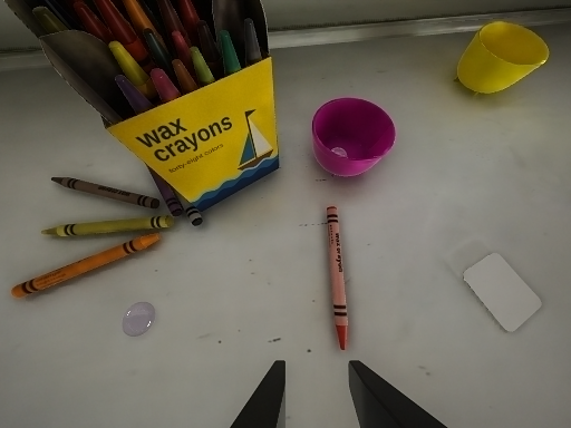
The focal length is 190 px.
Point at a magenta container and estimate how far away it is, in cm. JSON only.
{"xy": [355, 116], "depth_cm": 15.7}
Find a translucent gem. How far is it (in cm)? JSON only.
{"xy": [137, 317], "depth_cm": 11.6}
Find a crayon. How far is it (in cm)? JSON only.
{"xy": [334, 256], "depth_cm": 13.1}
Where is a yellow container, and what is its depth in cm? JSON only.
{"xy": [504, 58], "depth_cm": 19.2}
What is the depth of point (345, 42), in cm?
22.5
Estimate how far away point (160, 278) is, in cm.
13.3
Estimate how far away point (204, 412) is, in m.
0.108
